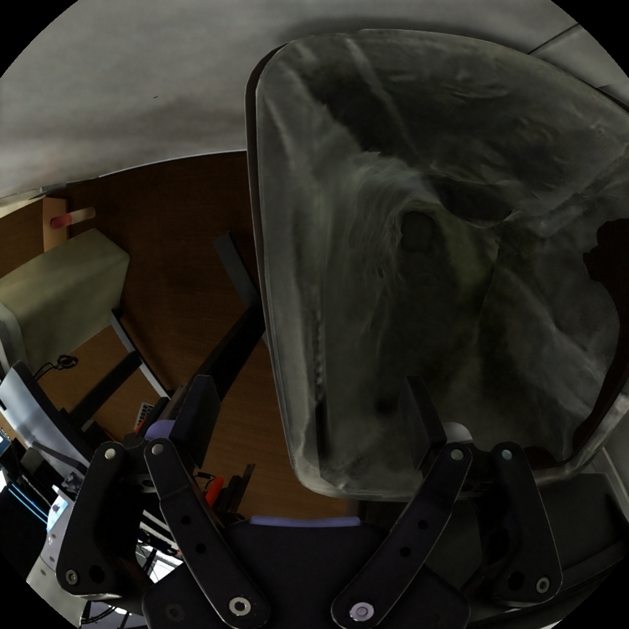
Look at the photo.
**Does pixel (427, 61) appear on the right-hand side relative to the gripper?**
yes

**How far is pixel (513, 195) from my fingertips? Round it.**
29 cm

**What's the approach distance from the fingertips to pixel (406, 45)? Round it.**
4 cm

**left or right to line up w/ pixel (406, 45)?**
right

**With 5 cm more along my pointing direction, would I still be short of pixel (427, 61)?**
no

